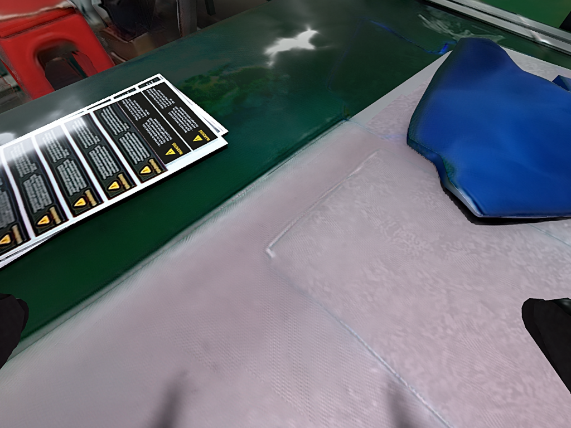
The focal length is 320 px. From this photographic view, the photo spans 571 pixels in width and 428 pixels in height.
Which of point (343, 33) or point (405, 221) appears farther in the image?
point (343, 33)

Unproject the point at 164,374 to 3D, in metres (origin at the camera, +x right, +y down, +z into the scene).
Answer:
(-0.065, 0.087, 0.172)

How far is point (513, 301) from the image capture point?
0.610 ft

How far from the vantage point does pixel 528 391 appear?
0.526 ft

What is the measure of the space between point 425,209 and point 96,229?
244mm

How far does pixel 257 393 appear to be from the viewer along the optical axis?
16.5 centimetres

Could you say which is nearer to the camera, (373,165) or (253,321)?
(253,321)

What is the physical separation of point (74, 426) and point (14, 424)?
3.2cm

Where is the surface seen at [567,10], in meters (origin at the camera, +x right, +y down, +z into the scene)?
(0.360, -0.260, 0.407)

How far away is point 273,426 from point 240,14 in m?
0.464

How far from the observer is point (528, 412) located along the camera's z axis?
0.155 meters

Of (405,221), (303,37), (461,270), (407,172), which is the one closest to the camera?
(461,270)

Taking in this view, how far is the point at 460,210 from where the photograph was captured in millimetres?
223

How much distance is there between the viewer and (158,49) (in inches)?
15.17

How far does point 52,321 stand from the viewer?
20.5 centimetres

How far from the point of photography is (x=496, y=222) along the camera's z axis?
216mm

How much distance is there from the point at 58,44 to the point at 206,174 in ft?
4.228
